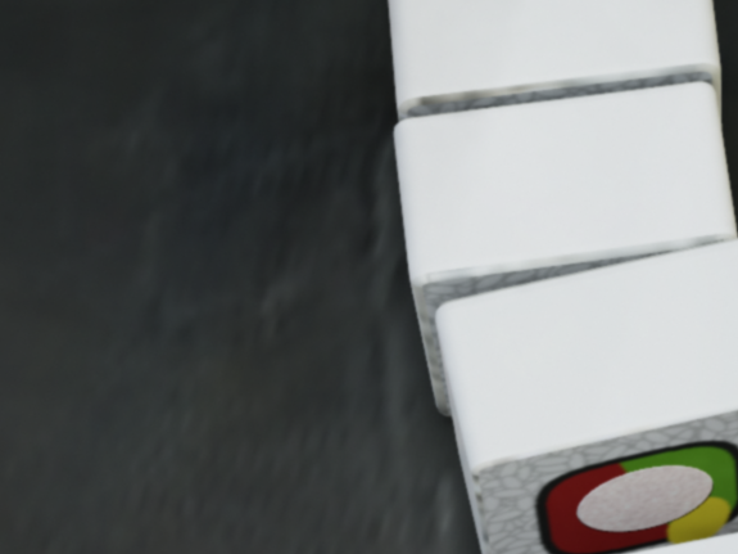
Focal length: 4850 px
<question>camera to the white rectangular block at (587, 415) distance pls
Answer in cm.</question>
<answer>54.0 cm</answer>
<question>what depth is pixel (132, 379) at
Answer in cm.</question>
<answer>59.0 cm</answer>
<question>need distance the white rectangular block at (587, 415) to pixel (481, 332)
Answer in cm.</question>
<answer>1.6 cm</answer>
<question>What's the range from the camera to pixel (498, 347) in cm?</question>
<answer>54.5 cm</answer>
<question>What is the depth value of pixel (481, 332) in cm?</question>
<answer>54.6 cm</answer>
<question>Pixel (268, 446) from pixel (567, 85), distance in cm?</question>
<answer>5.9 cm</answer>
